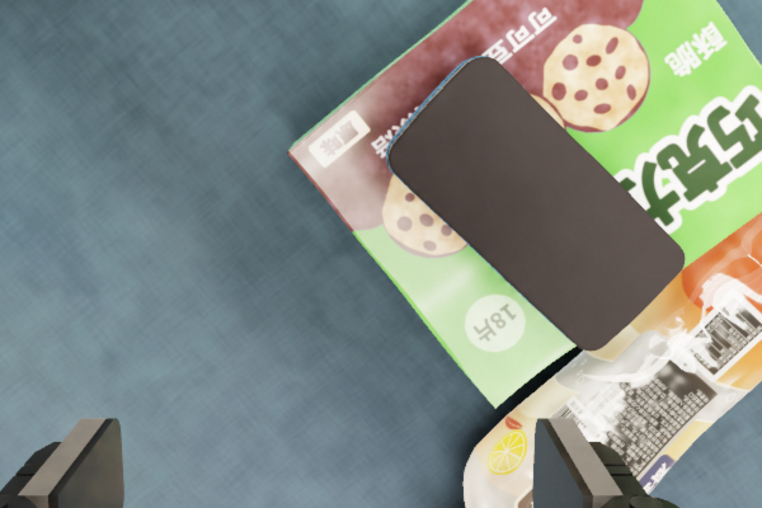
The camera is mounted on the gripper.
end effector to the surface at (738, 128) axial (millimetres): 159
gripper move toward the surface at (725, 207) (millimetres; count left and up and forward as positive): [-150, 31, 159]
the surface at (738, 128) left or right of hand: right
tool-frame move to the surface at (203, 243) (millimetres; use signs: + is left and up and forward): [64, 7, 212]
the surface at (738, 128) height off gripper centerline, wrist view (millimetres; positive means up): 61
